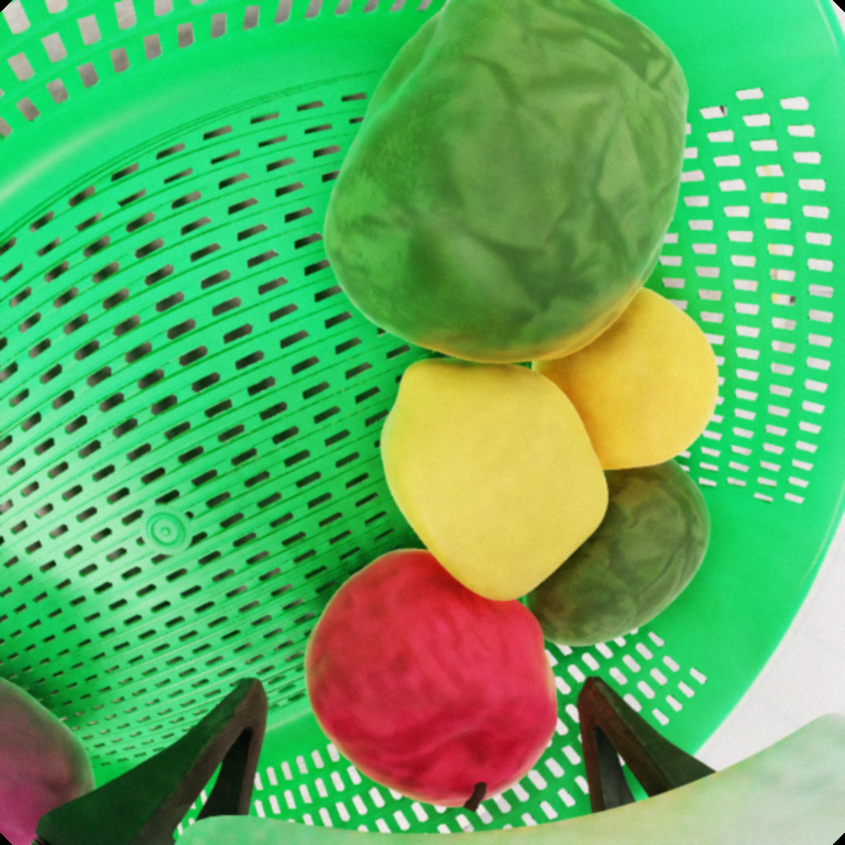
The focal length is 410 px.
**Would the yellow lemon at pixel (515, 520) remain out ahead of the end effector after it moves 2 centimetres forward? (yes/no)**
no

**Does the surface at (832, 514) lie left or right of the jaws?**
right

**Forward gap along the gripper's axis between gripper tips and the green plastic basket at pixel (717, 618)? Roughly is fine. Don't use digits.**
two centimetres

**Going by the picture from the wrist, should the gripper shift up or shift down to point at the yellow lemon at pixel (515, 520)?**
up

